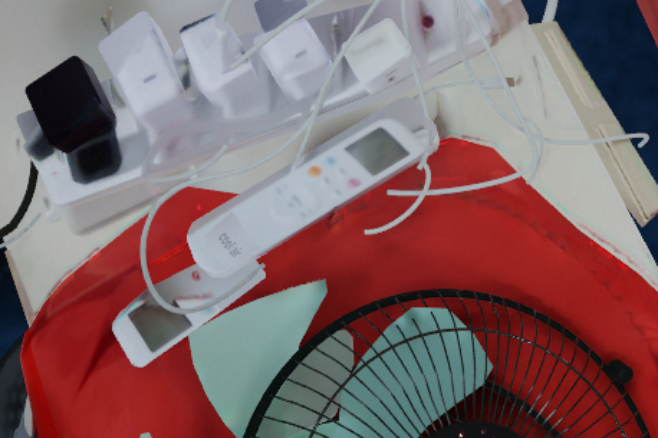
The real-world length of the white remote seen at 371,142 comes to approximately 17.1 cm.
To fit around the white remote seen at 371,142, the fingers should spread 4.1 cm.
